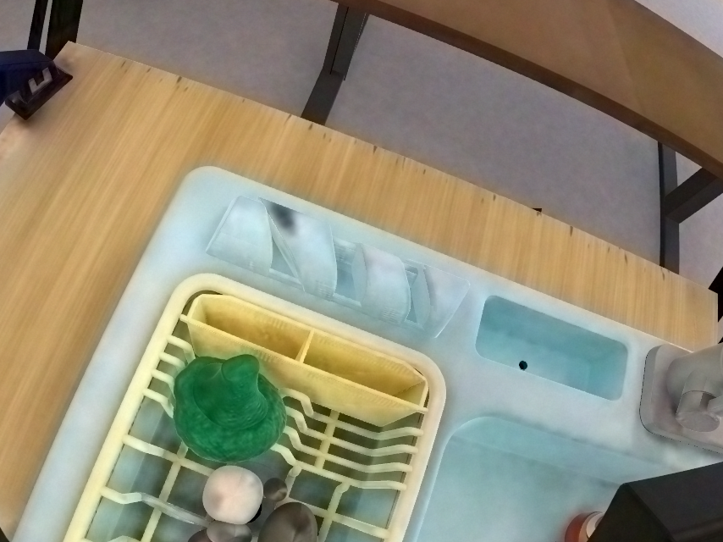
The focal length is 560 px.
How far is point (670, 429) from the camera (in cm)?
23.4
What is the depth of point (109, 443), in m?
0.21
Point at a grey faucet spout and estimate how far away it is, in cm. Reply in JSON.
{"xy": [717, 388], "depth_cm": 21.0}
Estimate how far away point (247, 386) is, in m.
0.21
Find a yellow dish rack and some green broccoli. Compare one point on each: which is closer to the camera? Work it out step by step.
Yellow dish rack: pixel (374, 395), depth ≈ 23.4 cm
Green broccoli: pixel (235, 429), depth ≈ 21.1 cm
Comparison: 21.1 < 23.4
Answer: green broccoli
